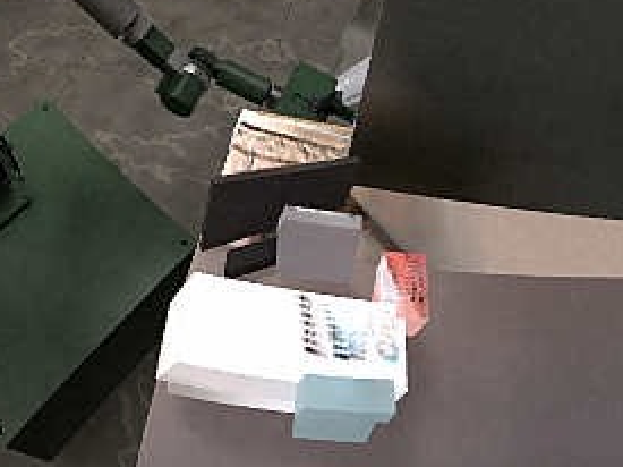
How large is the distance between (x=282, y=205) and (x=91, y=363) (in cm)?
56.3

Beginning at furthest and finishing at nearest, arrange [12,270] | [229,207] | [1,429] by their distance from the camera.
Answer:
[12,270] → [1,429] → [229,207]

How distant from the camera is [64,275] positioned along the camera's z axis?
2.813 feet

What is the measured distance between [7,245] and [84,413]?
1.069ft

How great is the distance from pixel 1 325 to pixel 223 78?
1.894 feet

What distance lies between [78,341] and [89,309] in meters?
0.06

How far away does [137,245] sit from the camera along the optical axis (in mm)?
902

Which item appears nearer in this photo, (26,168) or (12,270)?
(12,270)

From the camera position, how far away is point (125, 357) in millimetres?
917

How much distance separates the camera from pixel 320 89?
2.517ft

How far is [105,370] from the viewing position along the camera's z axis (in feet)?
2.87

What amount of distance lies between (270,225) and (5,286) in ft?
2.11

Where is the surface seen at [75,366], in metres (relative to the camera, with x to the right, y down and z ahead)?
(-0.389, 0.229, 0.783)

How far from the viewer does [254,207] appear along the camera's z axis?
44.8 centimetres

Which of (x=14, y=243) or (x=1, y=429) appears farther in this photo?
(x=14, y=243)

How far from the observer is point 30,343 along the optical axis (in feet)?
2.59

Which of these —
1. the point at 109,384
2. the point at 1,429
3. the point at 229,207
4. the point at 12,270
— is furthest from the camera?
the point at 109,384

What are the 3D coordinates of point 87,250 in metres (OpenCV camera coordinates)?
(-0.406, 0.048, 0.886)

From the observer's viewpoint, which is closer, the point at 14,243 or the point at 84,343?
the point at 84,343

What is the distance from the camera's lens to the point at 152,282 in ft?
2.86

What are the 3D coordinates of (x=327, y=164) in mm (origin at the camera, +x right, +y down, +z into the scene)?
(13, -58, 432)

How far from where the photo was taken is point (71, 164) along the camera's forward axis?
971mm

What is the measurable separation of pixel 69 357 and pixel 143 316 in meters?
0.16
